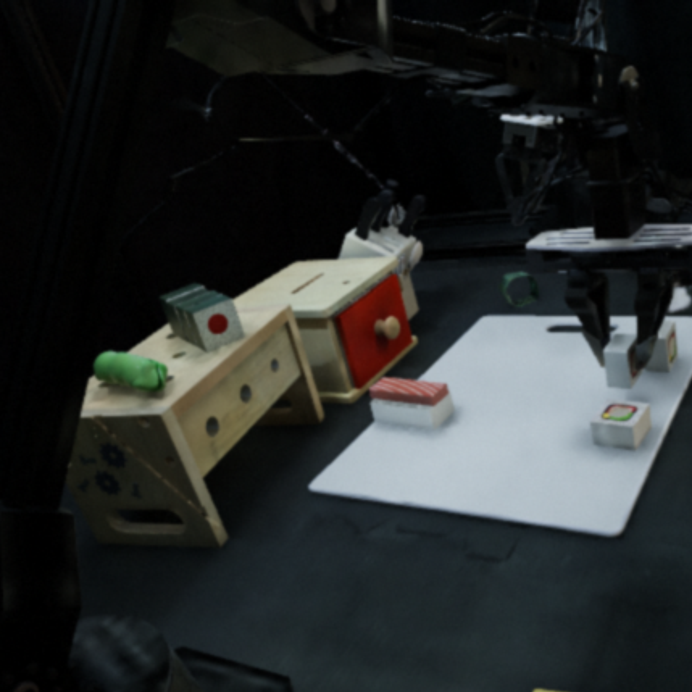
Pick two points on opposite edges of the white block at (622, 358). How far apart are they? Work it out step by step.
Physical size ≈ 4.8 cm
Endpoints: (620, 334), (626, 388)
Size in pixels = √((626 − 620)² + (388 − 334)²) = 54 px
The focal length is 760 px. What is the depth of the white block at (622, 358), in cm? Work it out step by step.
Distance = focal length × physical size ÷ size in pixels = 760 × 4.8 ÷ 54 = 67.6 cm
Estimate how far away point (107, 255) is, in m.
0.309
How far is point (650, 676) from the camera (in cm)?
41.4
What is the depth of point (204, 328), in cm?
63.7
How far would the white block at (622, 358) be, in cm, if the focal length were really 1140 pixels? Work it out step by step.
Distance = focal length × physical size ÷ size in pixels = 1140 × 4.8 ÷ 54 = 101.3 cm
